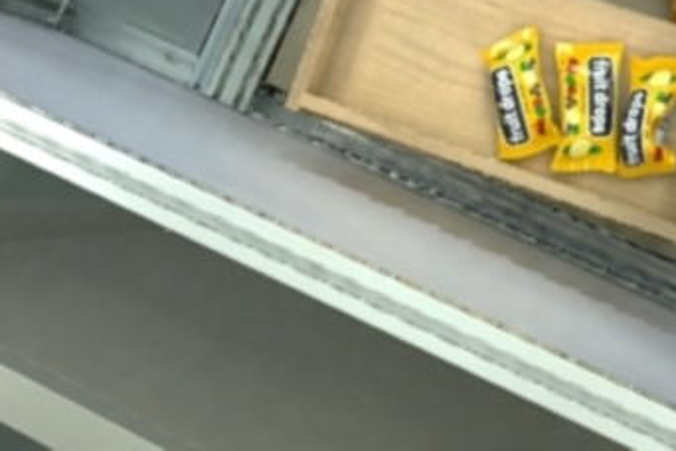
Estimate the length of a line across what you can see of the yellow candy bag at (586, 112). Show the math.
Actual size ≈ 11.9 cm
Edges: (585, 170), (589, 45)
Size in pixels = √((589 - 585)² + (170 - 45)²) = 125 px
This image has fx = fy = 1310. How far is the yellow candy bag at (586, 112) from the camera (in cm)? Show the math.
Distance from the camera = focal length · actual size / size in pixels = 1310 · 11.9 / 125 = 124.7 cm
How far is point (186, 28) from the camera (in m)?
1.779
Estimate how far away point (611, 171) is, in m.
1.239
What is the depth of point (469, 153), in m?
1.223
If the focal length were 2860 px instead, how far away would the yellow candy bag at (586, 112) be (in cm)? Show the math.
Distance from the camera = focal length · actual size / size in pixels = 2860 · 11.9 / 125 = 272.3 cm
